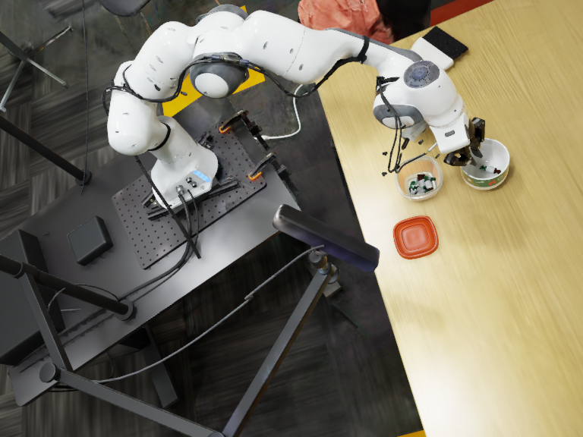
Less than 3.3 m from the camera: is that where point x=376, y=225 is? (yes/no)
Yes.
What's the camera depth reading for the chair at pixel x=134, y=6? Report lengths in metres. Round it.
2.5 m.
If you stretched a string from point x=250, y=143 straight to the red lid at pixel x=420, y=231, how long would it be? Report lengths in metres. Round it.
0.6 m.
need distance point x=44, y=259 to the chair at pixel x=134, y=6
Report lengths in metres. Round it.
1.4 m.
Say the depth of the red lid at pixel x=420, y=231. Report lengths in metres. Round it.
1.4 m.
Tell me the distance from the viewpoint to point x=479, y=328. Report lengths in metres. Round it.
1.2 m.
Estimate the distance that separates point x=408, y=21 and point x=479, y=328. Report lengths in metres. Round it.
1.2 m.
